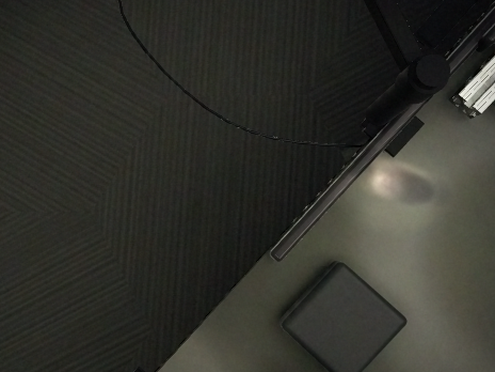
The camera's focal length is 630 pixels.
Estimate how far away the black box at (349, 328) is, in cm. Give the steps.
Actual span ≈ 11.5 cm
Endpoints: (307, 289), (378, 354)
Span in the image = √((378 − 307)² + (354 − 289)²) = 96 px
Depth = focal length × actual span ÷ span in the image = 630 × 11.5 ÷ 96 = 75.5 cm
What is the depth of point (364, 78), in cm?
164.8
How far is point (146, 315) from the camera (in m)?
1.681
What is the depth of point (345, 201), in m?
0.842
